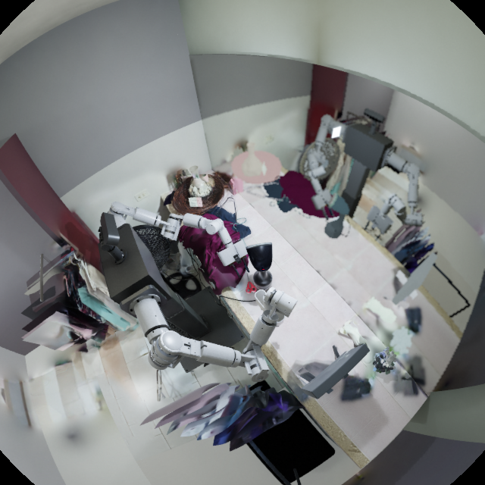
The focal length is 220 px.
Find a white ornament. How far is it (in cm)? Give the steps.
Pixel: (201, 186)
Edge pixels: (188, 190), (204, 180)
Apparent size = √((204 − 188)² + (190 − 180)²) = 19 px
Real size ≈ 14.5 cm
Depth = focal length × real size / apparent size = 220 × 14.5 / 19 = 167.9 cm
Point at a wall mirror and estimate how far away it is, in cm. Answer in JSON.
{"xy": [423, 208], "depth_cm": 49.1}
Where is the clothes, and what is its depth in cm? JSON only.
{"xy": [228, 425], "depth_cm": 83.3}
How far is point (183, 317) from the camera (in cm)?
127.8
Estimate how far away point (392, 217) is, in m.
0.617
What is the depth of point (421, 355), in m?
0.692
